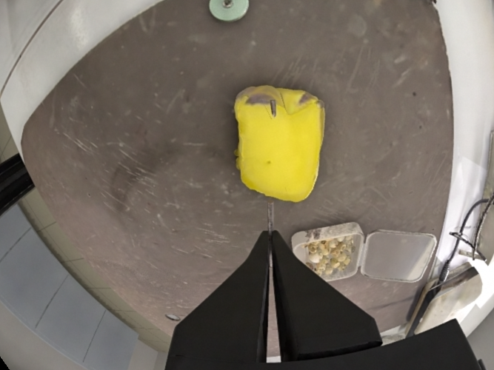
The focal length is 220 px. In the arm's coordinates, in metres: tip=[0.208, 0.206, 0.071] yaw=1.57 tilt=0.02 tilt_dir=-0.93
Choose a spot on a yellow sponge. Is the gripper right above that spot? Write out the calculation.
Yellow sponge: pixel (296, 146)
Where the gripper would land: (269, 190)
Gap right in the picture ≈ 0.015 m
Gap up in the picture ≈ 0.042 m
Picture right, in the arm's axes = (cos(yaw), sin(yaw)) = (cos(1.57), sin(1.57)) = (0.001, 1.000)
Picture up, in the arm's axes = (-sin(yaw), cos(yaw)) = (-1.000, 0.001)
Move = gap right * picture right + gap up * picture up = 0.015 * (0.001, 1.000) + 0.042 * (-1.000, 0.001) = (-0.042, 0.015) m
Target = tip + move = (0.208, 0.206) + (-0.042, 0.015) = (0.166, 0.221) m
Length of the move = sqrt((-0.042)^2 + 0.015^2) = 0.045 m
Lined up (within 0.02 m)? 0.045 >= 0.02, so no
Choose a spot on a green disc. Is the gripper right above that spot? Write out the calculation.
Green disc: pixel (226, 1)
Where the gripper would land: (269, 190)
Gap right in the picture ≈ -0.022 m
Gap up in the picture ≈ 0.125 m
Picture right, in the arm's axes = (cos(yaw), sin(yaw)) = (cos(1.57), sin(1.57)) = (0.001, 1.000)
Picture up, in the arm's axes = (-sin(yaw), cos(yaw)) = (-1.000, 0.001)
Move = gap right * picture right + gap up * picture up = -0.022 * (0.001, 1.000) + 0.125 * (-1.000, 0.001) = (-0.125, -0.022) m
Target = tip + move = (0.208, 0.206) + (-0.125, -0.022) = (0.083, 0.184) m
Length of the move = sqrt((-0.125)^2 + (-0.022)^2) = 0.127 m
Lined up (within 0.02 m)? 0.127 >= 0.02, so no
